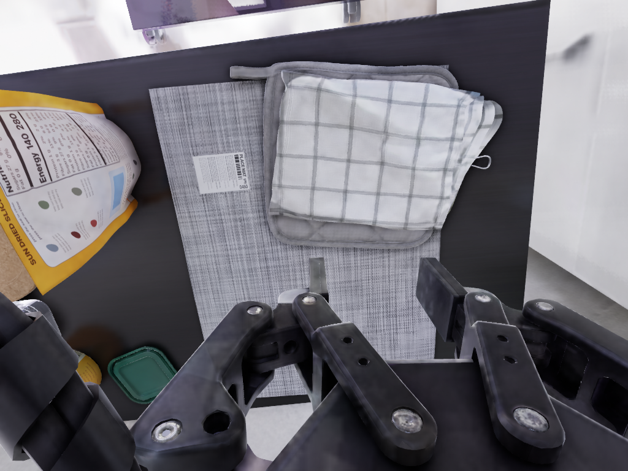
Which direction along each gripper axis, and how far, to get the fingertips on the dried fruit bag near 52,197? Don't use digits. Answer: left twenty-four centimetres, then up one centimetre, then forward thirteen centimetres
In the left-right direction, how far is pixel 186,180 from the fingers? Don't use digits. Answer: left seventeen centimetres
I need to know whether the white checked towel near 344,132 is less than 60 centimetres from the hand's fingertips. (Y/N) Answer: Y
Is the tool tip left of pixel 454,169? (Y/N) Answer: Y
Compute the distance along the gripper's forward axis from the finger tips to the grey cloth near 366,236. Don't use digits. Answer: twenty-six centimetres
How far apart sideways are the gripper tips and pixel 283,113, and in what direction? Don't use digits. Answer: left five centimetres
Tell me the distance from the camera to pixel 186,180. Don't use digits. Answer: forty-two centimetres
